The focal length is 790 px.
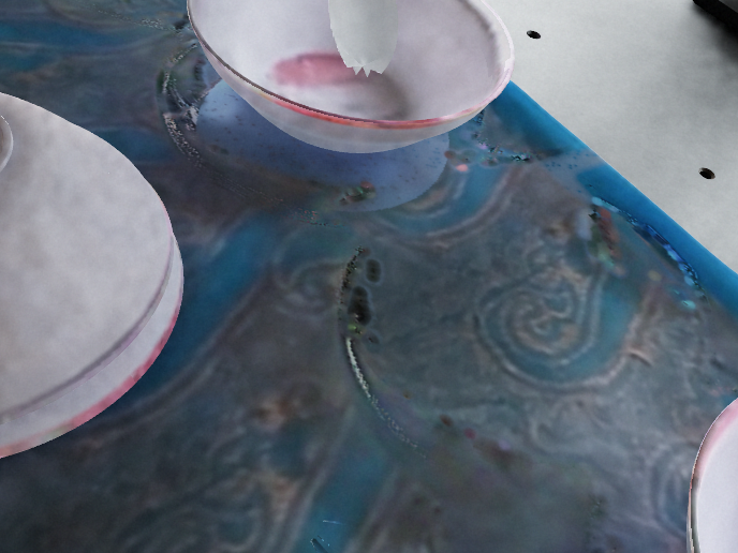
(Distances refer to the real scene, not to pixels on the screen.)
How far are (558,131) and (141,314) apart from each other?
0.845 feet

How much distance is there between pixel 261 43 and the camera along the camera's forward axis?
0.416 meters

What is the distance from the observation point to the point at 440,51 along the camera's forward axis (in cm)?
42.7

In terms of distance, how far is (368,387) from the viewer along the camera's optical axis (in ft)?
1.006

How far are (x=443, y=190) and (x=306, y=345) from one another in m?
0.122

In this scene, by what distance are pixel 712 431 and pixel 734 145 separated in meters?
0.420

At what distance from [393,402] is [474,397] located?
1.32 inches

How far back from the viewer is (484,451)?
297mm

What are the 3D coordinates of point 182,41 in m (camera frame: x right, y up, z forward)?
(-0.102, 0.128, 0.432)

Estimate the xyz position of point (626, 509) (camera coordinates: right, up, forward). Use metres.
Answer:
(0.095, -0.086, 0.292)

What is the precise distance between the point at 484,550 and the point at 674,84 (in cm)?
50.4

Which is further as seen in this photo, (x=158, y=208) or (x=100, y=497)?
(x=158, y=208)

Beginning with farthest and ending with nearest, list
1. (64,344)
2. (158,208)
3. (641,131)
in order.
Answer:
(641,131), (158,208), (64,344)

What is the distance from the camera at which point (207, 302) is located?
320mm

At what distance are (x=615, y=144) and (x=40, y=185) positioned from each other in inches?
17.12

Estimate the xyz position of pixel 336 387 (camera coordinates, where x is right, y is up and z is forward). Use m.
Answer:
(-0.013, -0.043, 0.304)

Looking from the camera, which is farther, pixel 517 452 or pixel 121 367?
pixel 517 452

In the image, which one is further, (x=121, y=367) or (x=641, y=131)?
(x=641, y=131)

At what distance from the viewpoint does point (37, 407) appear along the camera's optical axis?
10.05 inches

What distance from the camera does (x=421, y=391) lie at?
1.016 ft

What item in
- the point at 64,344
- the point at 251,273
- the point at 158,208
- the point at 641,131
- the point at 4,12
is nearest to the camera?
the point at 64,344

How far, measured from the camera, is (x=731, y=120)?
63.1 cm

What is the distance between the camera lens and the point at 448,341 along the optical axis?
0.329 metres
